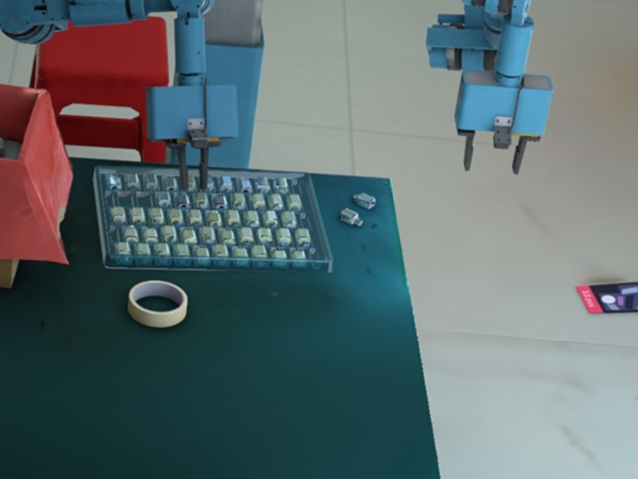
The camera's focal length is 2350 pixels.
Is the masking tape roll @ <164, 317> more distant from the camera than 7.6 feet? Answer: yes
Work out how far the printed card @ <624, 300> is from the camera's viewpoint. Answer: roughly 17 feet
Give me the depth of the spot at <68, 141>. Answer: roughly 17 feet
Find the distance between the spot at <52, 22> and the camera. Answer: roughly 13 feet
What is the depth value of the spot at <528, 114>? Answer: roughly 12 feet
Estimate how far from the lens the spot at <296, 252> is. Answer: roughly 12 feet
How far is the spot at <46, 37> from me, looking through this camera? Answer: roughly 13 feet
